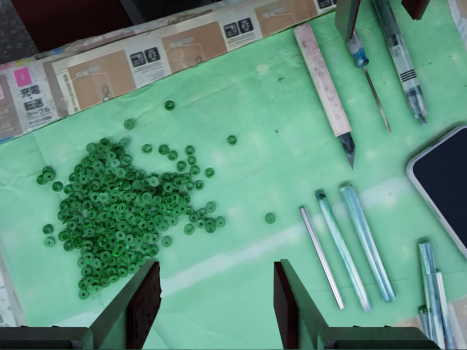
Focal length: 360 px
Pointing the fingers straight at the translucent blue-green rod at column 359, row 287 calls for a shift of 0.128 m right and 0.077 m down.
The horizontal offset in the image from the tool tip to the pink utility knife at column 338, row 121 is 0.107 m right.
The side-to-side move that centers the gripper on the pale blue rod at column 446, row 315 is 0.210 m right.
In the pointing direction, the distance still to close between the jaws and the pale blue rod at column 446, row 315 is 0.174 m.
In the plane perpendicular to the gripper's axis, the tool must move to align with the surface at column 372, row 17 by 0.144 m right and 0.183 m up.
